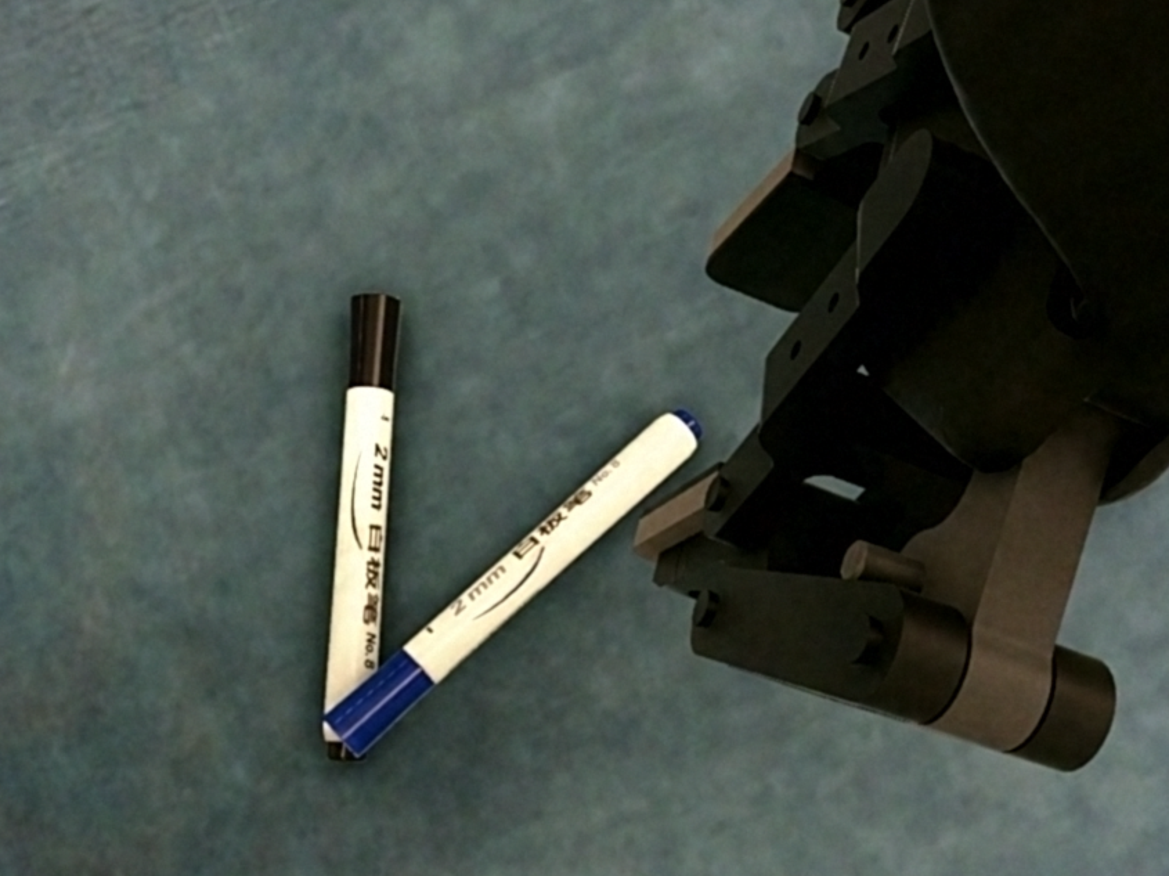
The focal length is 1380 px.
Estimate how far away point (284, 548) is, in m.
0.433
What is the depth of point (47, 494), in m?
0.433
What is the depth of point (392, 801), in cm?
42.2
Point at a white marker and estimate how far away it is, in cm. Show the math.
Position in the image: (442, 658)
Edges: (419, 665), (694, 418)
Apparent size = sqrt((694 - 419)**2 + (665 - 418)**2) = 370 px
True size ~ 11.3 cm
Distance = focal length * true size / apparent size = 1380 * 11.3 / 370 = 42.1 cm
